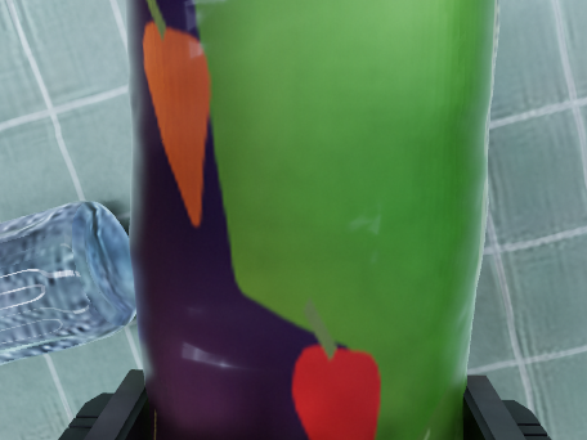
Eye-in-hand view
Please determine how far apart the spot at pixel column 545, row 138 and the spot at pixel column 112, row 10 are. Answer in inches. No need to be exact. Answer in a sentence.
That's roughly 7 in.
distance from the spot at pixel column 529, row 153 to the spot at pixel column 431, row 420? Answer in inches. No need to be exact. Tell me briefly.
Estimated: 6 in.
Distance to the spot at pixel column 112, row 10 exceeds distance to the spot at pixel column 431, row 420 by how much? Answer in inches. No need to be exact. Answer in a sentence.
The gap is 6 in.
Estimate how far from the lens the spot at pixel column 112, row 117 is. Answer in inches. No need to be exact. Tell me briefly.
Roughly 11 in from the viewpoint.
Give the depth of the spot at pixel column 437, row 221 relative to the camera. Answer in inches. No need to be exact. Tell me briefly.
Maybe 4 in.
